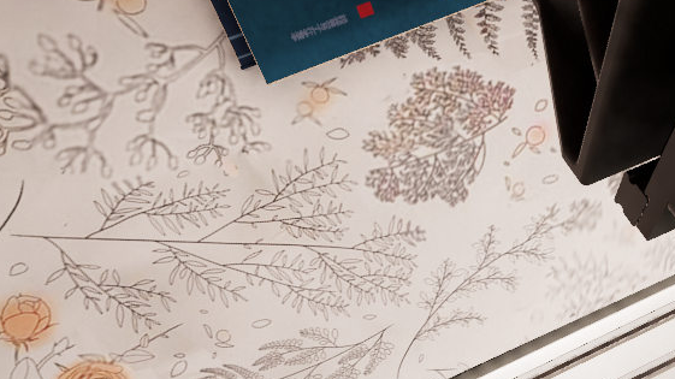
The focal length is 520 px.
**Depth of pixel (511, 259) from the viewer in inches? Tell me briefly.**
I'd say 9.4 inches.

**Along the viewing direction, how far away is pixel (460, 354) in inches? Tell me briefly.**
Maybe 9.6 inches.

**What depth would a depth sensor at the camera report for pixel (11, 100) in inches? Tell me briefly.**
8.7 inches or so.

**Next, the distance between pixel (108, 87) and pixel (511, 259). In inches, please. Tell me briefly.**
It's about 7.1 inches.

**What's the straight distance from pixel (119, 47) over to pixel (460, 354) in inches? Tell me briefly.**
My estimate is 7.6 inches.

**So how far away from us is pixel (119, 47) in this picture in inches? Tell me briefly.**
The camera is 8.6 inches from pixel (119, 47).

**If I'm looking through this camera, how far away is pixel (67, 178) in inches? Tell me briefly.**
About 8.9 inches.

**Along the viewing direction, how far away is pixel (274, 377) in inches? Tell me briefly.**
Approximately 9.6 inches.

